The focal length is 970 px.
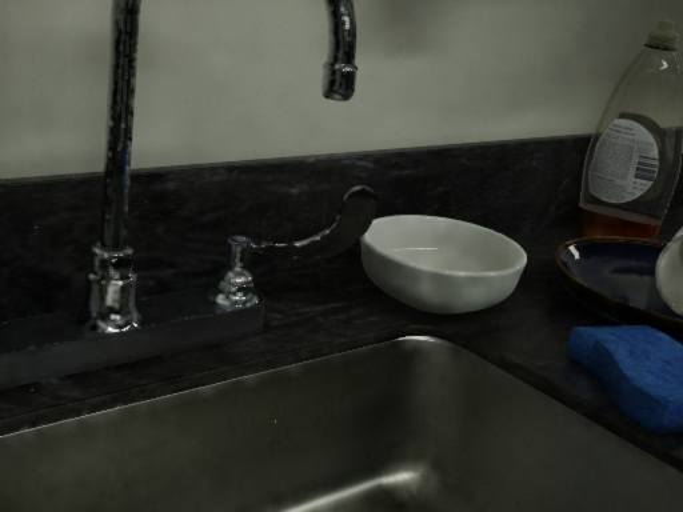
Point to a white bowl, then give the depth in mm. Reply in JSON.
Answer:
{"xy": [412, 274], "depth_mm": 743}

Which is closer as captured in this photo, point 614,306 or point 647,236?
point 614,306

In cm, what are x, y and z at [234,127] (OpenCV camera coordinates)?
(-8.3, -10.0, 75.3)

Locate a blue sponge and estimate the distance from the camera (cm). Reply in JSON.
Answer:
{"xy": [612, 352], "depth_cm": 70.1}

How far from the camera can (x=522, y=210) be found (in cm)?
100.9

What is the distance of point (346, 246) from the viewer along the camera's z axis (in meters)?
0.724

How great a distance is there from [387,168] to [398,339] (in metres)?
0.174

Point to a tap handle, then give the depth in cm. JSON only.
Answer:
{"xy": [356, 216], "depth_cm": 71.8}

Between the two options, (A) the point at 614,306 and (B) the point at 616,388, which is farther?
(A) the point at 614,306

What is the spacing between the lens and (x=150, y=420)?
629 millimetres

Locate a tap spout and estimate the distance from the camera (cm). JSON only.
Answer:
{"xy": [116, 84], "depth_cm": 59.0}

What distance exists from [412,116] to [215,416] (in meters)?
0.349

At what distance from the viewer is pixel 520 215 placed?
3.317 ft

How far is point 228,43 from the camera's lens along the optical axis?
72.4cm

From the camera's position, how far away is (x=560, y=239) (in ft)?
3.363

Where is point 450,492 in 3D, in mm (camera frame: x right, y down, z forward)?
(87, 191, 782)

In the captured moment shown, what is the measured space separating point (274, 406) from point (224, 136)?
0.692 feet

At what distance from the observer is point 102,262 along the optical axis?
0.625 metres

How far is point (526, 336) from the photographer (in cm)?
77.2

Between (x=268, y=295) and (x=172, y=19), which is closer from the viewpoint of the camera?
(x=172, y=19)

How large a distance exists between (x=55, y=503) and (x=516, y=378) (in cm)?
33.7
